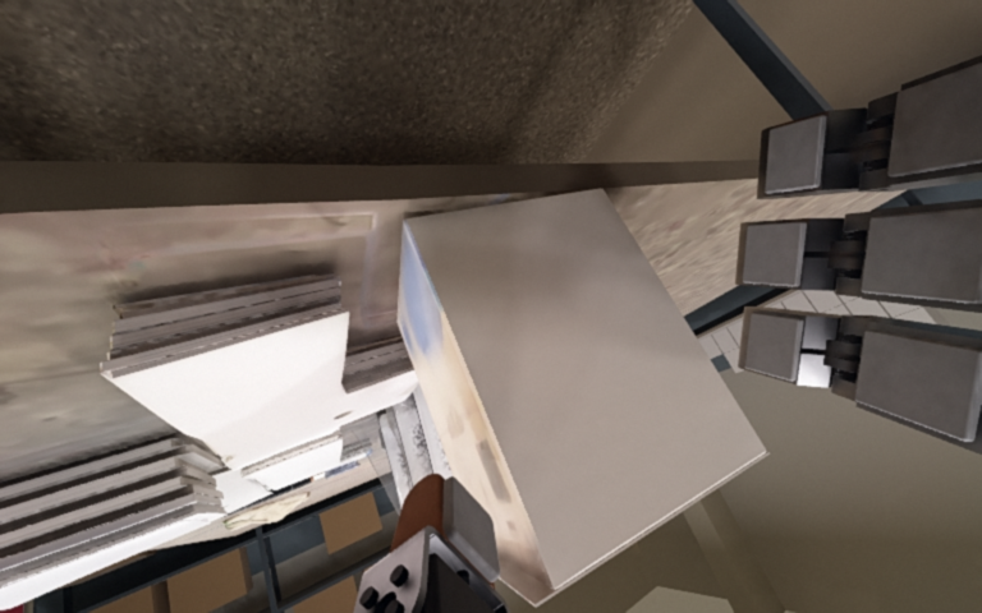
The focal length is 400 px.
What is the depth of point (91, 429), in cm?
23.6
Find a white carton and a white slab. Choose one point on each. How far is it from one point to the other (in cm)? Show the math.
White carton: at (609, 443), depth ≈ 14.8 cm
White slab: at (30, 590), depth ≈ 26.7 cm
Gap across the image ≈ 37.9 cm
Depth gap = 26.7 - 14.8 = 11.9 cm
Distance = sqrt(gap across the image^2 + depth gap^2) = sqrt(37.9^2 + 11.9^2) = 39.7 cm
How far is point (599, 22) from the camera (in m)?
0.973
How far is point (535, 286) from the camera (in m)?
0.171
